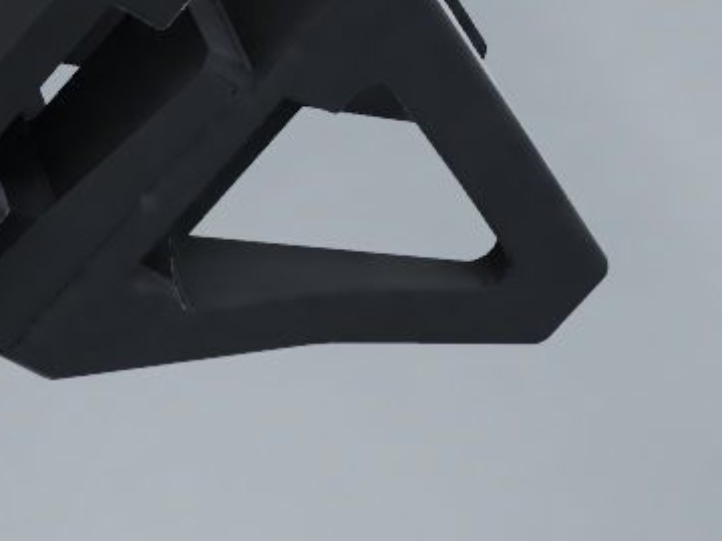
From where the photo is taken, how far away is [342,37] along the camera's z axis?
400mm

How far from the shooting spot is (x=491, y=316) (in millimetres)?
454

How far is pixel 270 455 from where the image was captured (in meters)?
1.633

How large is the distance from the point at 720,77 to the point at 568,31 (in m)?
0.097

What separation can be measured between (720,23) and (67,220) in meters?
1.535

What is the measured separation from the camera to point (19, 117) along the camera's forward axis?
0.422 metres

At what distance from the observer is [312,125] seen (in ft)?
6.130

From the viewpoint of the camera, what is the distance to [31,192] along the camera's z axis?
40.8cm

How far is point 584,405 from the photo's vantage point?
1.643 m

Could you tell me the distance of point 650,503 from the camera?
157.8 cm

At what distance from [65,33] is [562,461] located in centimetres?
123.6

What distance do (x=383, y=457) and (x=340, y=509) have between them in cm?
4.1

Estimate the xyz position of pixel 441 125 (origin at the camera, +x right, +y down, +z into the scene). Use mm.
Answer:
(9, -17, 423)

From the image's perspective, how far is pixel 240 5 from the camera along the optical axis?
0.409m

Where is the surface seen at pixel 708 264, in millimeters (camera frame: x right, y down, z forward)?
(165, -3, 1729)

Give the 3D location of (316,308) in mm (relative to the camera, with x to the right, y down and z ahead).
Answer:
(-5, 5, 438)
